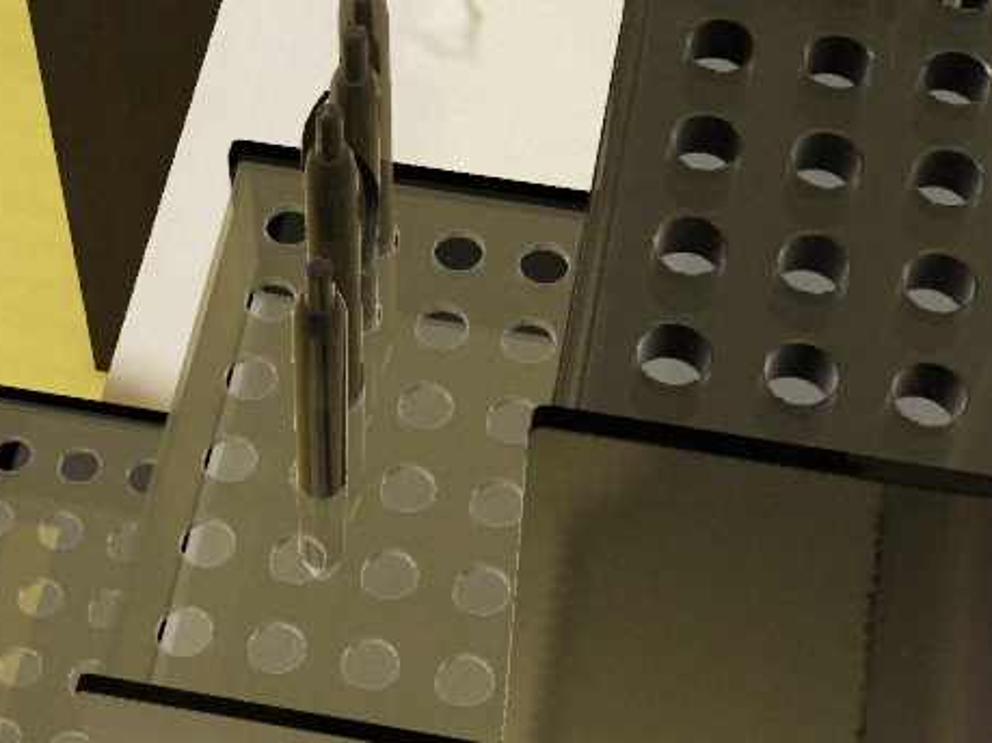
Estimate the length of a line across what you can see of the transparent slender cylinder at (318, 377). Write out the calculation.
Actual span ≈ 1.0 cm
Endpoints: (294, 377), (347, 377)
Apparent span = 347 - 294 = 53 px
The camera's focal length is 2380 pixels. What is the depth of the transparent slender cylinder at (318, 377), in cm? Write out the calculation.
Depth = focal length × actual span / apparent span = 2380 × 1.0 / 53 = 44.9 cm
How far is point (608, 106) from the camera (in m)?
0.386
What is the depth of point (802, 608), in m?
0.383
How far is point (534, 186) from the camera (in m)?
0.535
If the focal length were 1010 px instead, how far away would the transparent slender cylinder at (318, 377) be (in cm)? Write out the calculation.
Depth = focal length × actual span / apparent span = 1010 × 1.0 / 53 = 19.1 cm
